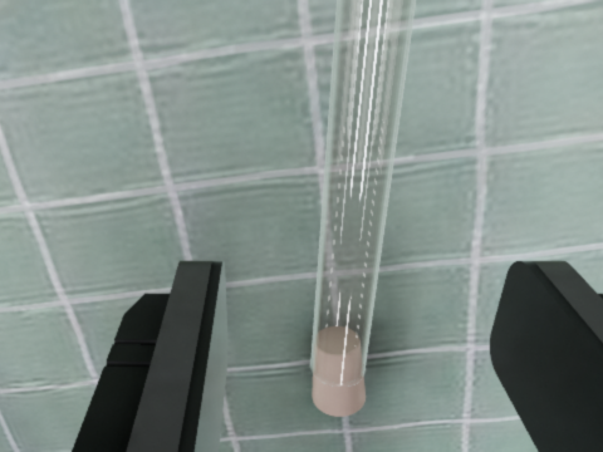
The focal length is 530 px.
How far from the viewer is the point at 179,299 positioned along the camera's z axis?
72 millimetres

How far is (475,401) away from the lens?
21.4 centimetres

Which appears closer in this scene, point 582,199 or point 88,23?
point 88,23

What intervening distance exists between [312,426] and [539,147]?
5.36 inches

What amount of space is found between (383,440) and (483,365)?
0.174 feet

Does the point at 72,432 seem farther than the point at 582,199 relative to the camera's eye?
Yes

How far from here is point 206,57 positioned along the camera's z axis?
0.147 metres

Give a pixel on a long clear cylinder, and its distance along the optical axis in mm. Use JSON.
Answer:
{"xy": [371, 103], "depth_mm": 135}

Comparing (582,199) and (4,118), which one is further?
(582,199)

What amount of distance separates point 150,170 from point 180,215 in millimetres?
18

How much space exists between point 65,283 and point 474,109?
14.3cm

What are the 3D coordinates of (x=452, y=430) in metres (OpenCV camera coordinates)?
(0.061, 0.083, 0.223)

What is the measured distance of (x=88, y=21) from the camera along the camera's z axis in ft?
0.464

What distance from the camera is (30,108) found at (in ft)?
0.497

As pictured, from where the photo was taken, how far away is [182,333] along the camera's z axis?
0.216 feet

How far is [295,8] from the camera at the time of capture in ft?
0.468

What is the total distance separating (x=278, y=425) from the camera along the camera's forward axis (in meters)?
0.218

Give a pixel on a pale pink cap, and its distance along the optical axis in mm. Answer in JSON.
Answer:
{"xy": [331, 401], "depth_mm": 186}

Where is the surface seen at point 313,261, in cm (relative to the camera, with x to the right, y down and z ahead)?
(0.4, 1.2, 18.1)
